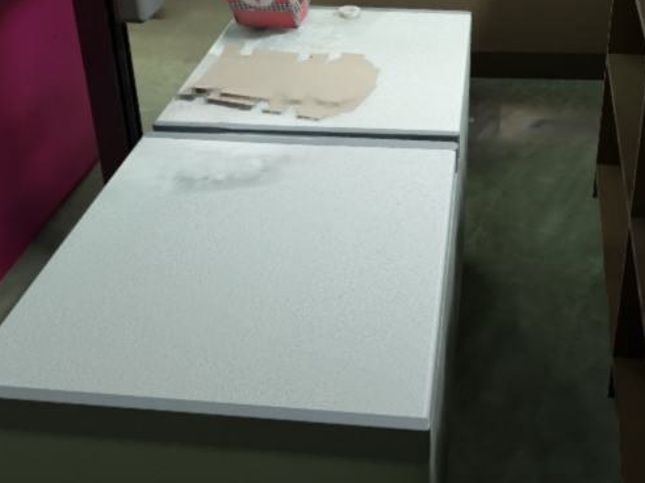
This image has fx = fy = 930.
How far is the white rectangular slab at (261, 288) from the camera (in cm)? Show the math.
True span ≈ 69.8 cm
Endpoints: (42, 270), (442, 303)
Span in pixels = sqrt((442 - 42)^2 + (303 - 270)^2) = 401 px
Depth = focal length * true span / span in pixels = 930 * 69.8 / 401 = 161.9 cm
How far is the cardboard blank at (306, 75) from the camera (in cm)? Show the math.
True span ≈ 43.8 cm
Endpoints: (208, 68), (375, 81)
Span in pixels = sqrt((375 - 208)^2 + (81 - 68)^2) = 168 px
Depth = focal length * true span / span in pixels = 930 * 43.8 / 168 = 242.5 cm
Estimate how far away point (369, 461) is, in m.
1.32
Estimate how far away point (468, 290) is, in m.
2.96
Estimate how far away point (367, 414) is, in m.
1.30
